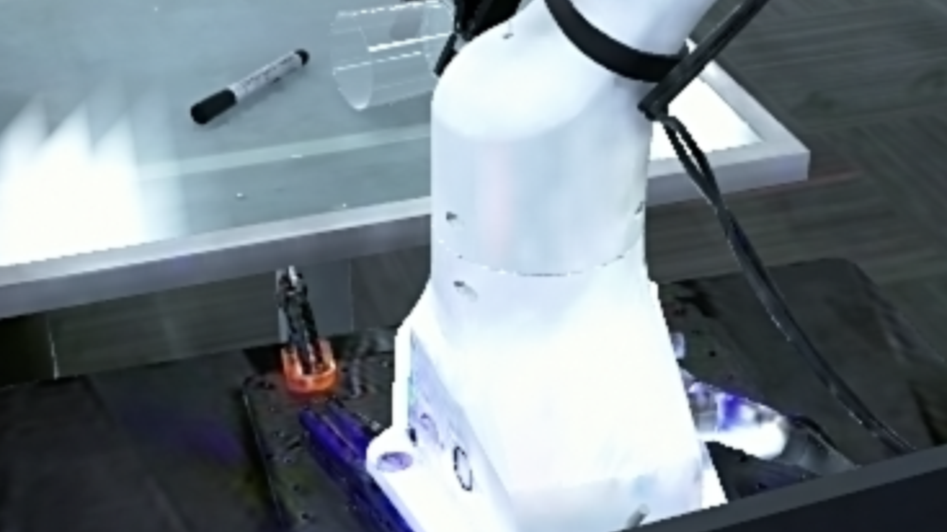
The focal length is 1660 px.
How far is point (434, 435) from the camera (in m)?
0.863
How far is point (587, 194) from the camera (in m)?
0.797
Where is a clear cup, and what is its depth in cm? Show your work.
Pixel: (375, 58)
Endpoints: (387, 5), (403, 100)
Apparent span = √((403 - 387)² + (100 - 5)²) = 96 px
Real span ≈ 7.7 cm
Distance = focal length · real span / apparent span = 1660 · 7.7 / 96 = 133.1 cm
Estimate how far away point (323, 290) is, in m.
1.561
